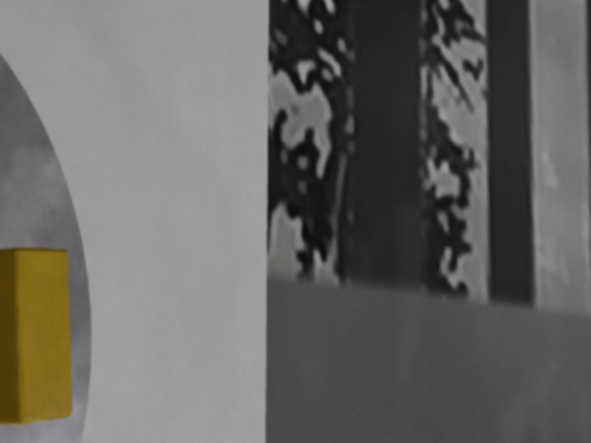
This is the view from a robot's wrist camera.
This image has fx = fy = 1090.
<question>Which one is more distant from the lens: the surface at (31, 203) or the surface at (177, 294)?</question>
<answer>surface at (177, 294)</answer>
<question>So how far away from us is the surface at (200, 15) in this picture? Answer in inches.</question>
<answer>25.5</answer>
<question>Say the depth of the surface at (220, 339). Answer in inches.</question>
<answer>25.3</answer>
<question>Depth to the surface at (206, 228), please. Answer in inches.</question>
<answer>25.1</answer>
